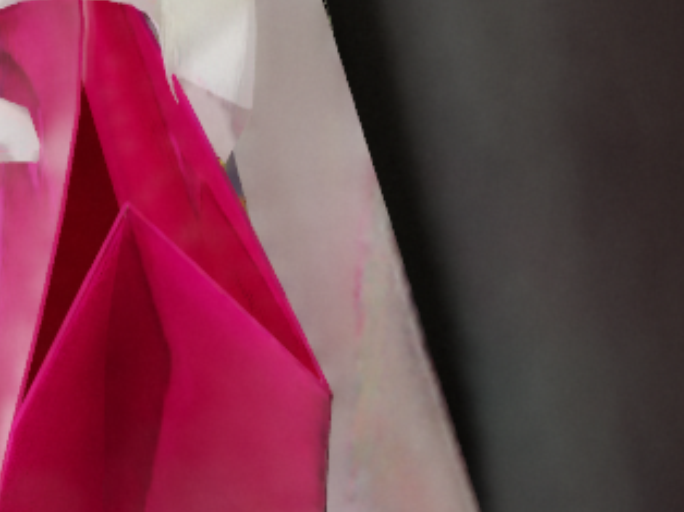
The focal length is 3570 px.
- Taking 0.8 metres as the threshold, is the surface at <556, 96> beyond it from the camera? Yes or no?
- No.
- what depth is the surface at <454, 391> at
Answer in meters. Answer in a sentence.
- The depth is 0.655 metres.
- Estimate how far from the lens the surface at <539, 428> is. Answer in meters. Tell me briefly.
- Around 0.618 metres.
- Compute the depth of the surface at <672, 275> in camera coordinates. Answer in meters. Answer in a sentence.
- It's 0.564 metres away.
- Give me the range from the camera to the surface at <373, 397>. Answer in meters. Tell me briefly.
- Looks like 0.652 metres.
- What's the distance to the surface at <543, 500> from the camera position? Answer in meters. Answer in a sentence.
- I'd say 0.618 metres.
- Quick one: depth of the surface at <637, 186>? Answer in meters. Answer in a sentence.
- It's about 0.575 metres away.
